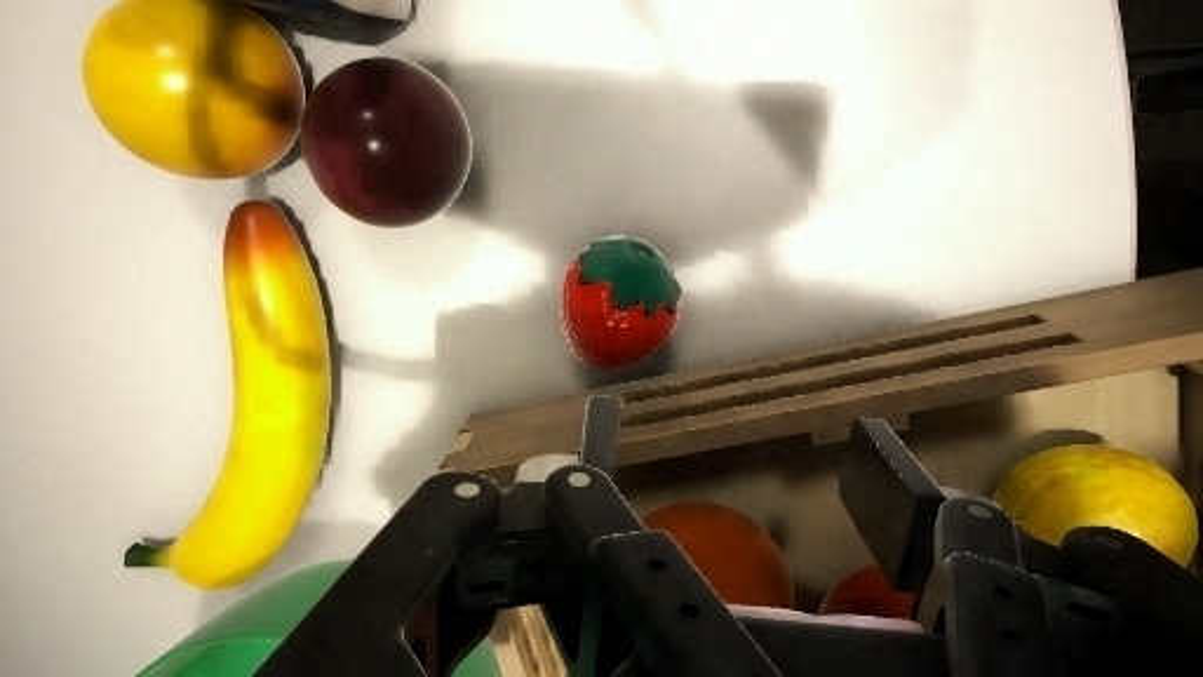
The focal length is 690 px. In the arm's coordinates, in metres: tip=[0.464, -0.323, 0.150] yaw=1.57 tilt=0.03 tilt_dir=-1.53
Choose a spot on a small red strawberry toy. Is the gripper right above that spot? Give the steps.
Small red strawberry toy: pixel (605, 323)
Spot straight below the gripper: (697, 312)
Offset right in the picture ~ -0.034 m
Offset up in the picture ~ 0.007 m
Picture right, in the arm's axes = (cos(yaw), sin(yaw)) = (cos(1.57), sin(1.57)) = (0.001, 1.000)
Picture up, in the arm's axes = (-sin(yaw), cos(yaw)) = (-1.000, 0.001)
Move = offset right * picture right + offset up * picture up = -0.034 * (0.001, 1.000) + 0.007 * (-1.000, 0.001) = (-0.007, -0.034) m
New position = tip + move = (0.464, -0.323) + (-0.007, -0.034) = (0.457, -0.357) m
Length of the move = sqrt((-0.007)**2 + (-0.034)**2) = 0.035 m
Lined up (within 0.02 m)? 0.035 >= 0.02, so no
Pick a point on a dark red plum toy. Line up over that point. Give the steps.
Dark red plum toy: pixel (381, 170)
Spot straight below the gripper: (697, 312)
Offset right in the picture ~ -0.105 m
Offset up in the picture ~ 0.050 m
Picture right, in the arm's axes = (cos(yaw), sin(yaw)) = (cos(1.57), sin(1.57)) = (0.001, 1.000)
Picture up, in the arm's axes = (-sin(yaw), cos(yaw)) = (-1.000, 0.001)
Move = offset right * picture right + offset up * picture up = -0.105 * (0.001, 1.000) + 0.050 * (-1.000, 0.001) = (-0.050, -0.105) m
New position = tip + move = (0.464, -0.323) + (-0.050, -0.105) = (0.414, -0.428) m
Length of the move = sqrt((-0.050)**2 + (-0.105)**2) = 0.116 m
Lined up before the move (within 0.02 m)? 0.116 >= 0.02, so no
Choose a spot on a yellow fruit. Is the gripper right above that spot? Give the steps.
Yellow fruit: pixel (214, 109)
Spot straight below the gripper: (697, 312)
Offset right in the picture ~ -0.155 m
Offset up in the picture ~ 0.063 m
Picture right, in the arm's axes = (cos(yaw), sin(yaw)) = (cos(1.57), sin(1.57)) = (0.001, 1.000)
Picture up, in the arm's axes = (-sin(yaw), cos(yaw)) = (-1.000, 0.001)
Move = offset right * picture right + offset up * picture up = -0.155 * (0.001, 1.000) + 0.063 * (-1.000, 0.001) = (-0.063, -0.155) m
New position = tip + move = (0.464, -0.323) + (-0.063, -0.155) = (0.401, -0.478) m
Length of the move = sqrt((-0.063)**2 + (-0.155)**2) = 0.167 m
Lined up (within 0.02 m)? 0.167 >= 0.02, so no
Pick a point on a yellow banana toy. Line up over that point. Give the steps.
Yellow banana toy: pixel (290, 461)
Spot straight below the gripper: (697, 312)
Offset right in the picture ~ -0.150 m
Offset up in the picture ~ -0.065 m
Picture right, in the arm's axes = (cos(yaw), sin(yaw)) = (cos(1.57), sin(1.57)) = (0.001, 1.000)
Picture up, in the arm's axes = (-sin(yaw), cos(yaw)) = (-1.000, 0.001)
Move = offset right * picture right + offset up * picture up = -0.150 * (0.001, 1.000) + (-0.065) * (-1.000, 0.001) = (0.065, -0.150) m
New position = tip + move = (0.464, -0.323) + (0.065, -0.150) = (0.529, -0.473) m
Length of the move = sqrt(0.065**2 + (-0.150)**2) = 0.163 m
Lined up before the move (within 0.02 m)? 0.163 >= 0.02, so no
